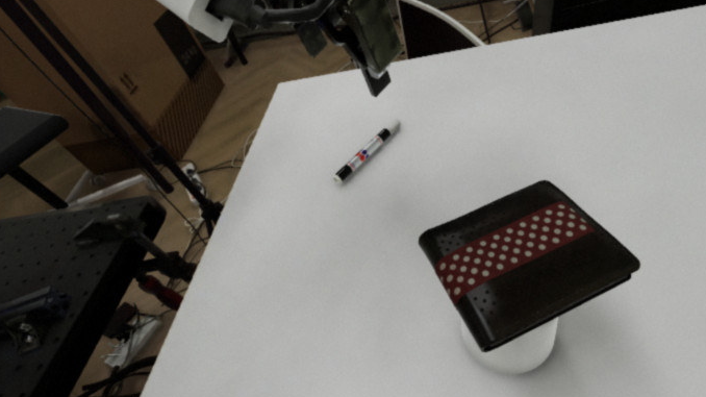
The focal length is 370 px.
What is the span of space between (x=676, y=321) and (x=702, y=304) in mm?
30

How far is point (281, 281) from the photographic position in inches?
17.93

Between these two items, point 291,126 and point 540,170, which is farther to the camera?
point 291,126

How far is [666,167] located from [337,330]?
420 millimetres

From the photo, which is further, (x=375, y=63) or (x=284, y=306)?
(x=284, y=306)

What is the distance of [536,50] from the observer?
0.635 m

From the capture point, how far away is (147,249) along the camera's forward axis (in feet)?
1.860

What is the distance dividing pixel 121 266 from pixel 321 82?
18.55 inches

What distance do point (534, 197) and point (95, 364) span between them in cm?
163.1

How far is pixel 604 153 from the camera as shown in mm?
441

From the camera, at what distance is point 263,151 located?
2.160 feet

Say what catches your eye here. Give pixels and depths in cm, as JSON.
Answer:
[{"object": "white power strip", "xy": [143, 340], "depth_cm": 135.1}, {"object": "dark wallet", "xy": [508, 245], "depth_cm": 22.5}]

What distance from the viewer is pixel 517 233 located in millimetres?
229

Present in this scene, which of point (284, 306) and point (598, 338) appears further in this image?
point (284, 306)

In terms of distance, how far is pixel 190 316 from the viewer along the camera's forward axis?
46.1 centimetres

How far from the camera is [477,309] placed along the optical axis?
20.5cm

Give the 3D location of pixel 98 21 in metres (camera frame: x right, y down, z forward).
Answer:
(-1.079, -0.752, 1.790)

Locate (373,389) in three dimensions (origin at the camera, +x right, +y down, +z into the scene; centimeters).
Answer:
(2.1, 18.0, 33.6)
